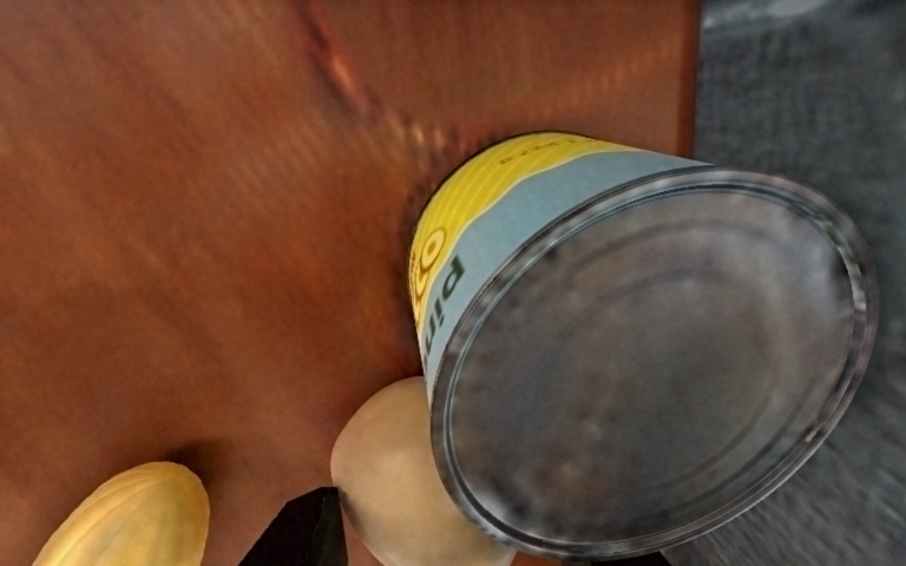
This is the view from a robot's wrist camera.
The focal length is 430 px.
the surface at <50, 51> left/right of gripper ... left
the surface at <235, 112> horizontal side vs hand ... left
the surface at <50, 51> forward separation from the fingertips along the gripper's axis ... 1.4 centimeters
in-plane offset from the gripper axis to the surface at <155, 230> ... left by 6.3 centimeters and up by 6.5 centimeters
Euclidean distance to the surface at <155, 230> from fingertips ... 9.2 centimeters
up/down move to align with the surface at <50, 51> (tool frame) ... up by 9.9 centimeters
